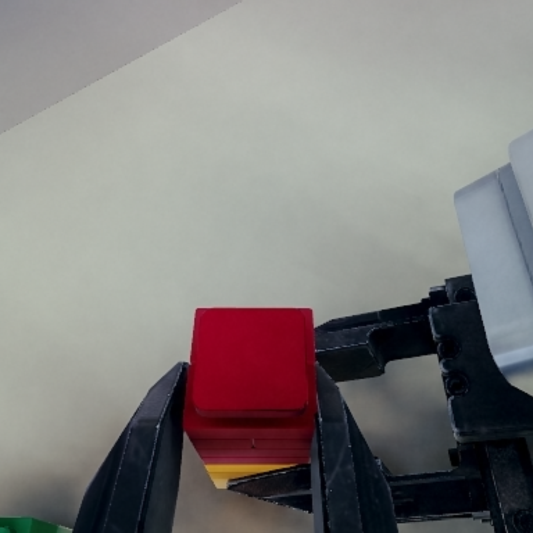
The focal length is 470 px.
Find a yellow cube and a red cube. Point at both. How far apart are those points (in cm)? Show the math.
Yellow cube: pixel (221, 471), depth ≈ 14.6 cm
Red cube: pixel (269, 374), depth ≈ 11.0 cm
Difference across the image ≈ 4.1 cm
Depth difference = 14.6 − 11.0 = 3.6 cm
Straight-line distance = √(difference across the image² + depth difference²) = √(4.1² + 3.6²) = 5.5 cm
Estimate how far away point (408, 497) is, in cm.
13.0
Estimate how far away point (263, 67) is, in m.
0.321
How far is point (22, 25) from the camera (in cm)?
34.2
